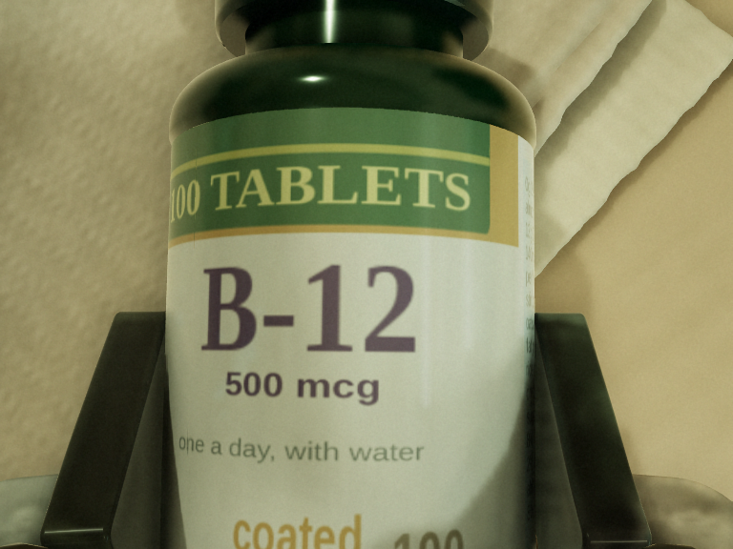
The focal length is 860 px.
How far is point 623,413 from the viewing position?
149mm

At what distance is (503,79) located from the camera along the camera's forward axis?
108 millimetres

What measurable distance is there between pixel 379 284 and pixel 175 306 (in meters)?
0.028

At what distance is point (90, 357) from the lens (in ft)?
0.461

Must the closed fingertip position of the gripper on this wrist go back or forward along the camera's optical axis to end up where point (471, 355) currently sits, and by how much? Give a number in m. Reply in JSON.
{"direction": "back", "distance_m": 0.025}

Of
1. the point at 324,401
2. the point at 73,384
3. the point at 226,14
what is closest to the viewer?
the point at 324,401

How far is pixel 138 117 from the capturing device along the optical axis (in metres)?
0.143

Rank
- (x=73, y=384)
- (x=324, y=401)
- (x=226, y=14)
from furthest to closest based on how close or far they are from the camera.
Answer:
(x=73, y=384) > (x=226, y=14) > (x=324, y=401)

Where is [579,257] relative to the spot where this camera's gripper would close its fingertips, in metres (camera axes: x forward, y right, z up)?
(0.027, 0.039, 0.014)

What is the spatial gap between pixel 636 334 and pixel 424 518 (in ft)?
0.232

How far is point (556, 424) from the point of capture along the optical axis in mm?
99

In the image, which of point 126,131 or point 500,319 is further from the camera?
point 126,131

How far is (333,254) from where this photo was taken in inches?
3.76

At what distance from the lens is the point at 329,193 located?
96 millimetres

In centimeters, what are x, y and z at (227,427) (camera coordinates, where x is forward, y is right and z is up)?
(9.7, -1.6, -1.7)

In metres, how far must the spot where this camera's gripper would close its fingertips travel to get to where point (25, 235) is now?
0.059

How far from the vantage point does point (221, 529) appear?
97mm

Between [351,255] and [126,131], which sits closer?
[351,255]

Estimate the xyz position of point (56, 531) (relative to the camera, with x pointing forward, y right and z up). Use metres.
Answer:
(0.087, -0.031, -0.026)

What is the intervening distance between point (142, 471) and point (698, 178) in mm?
107

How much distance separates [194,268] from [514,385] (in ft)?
0.135

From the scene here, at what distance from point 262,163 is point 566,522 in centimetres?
5.2

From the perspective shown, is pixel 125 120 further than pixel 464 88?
Yes

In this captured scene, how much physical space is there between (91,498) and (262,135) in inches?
1.72

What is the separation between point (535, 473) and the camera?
0.112 m

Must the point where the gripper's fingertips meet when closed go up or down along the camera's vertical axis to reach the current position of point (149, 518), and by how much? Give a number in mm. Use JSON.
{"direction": "down", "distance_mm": 18}

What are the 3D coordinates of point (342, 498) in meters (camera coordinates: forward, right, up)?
(0.093, -0.003, -0.024)
